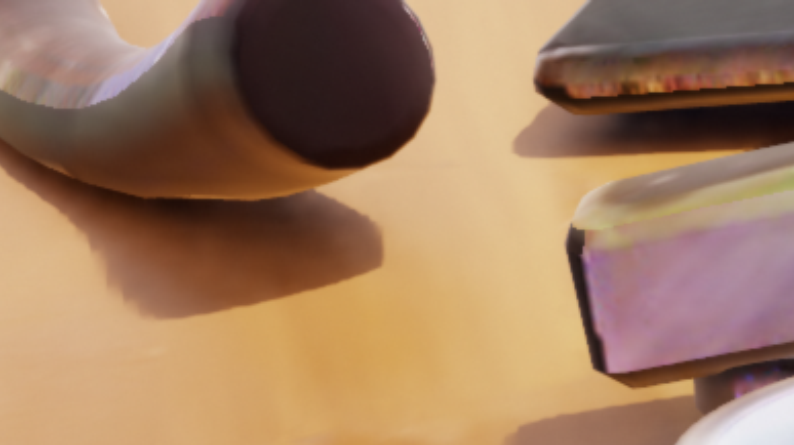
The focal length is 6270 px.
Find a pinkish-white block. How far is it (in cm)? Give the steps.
Location: (710, 255)
Edge pixels: (757, 150), (791, 358)
Span in the image = √((791 - 757)² + (358 - 150)²) = 211 px
Real span ≈ 2.3 cm
Distance = focal length · real span / span in the image = 6270 · 2.3 / 211 = 68.3 cm
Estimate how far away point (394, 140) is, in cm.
75.8
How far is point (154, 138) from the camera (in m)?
0.784
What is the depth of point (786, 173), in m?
0.678
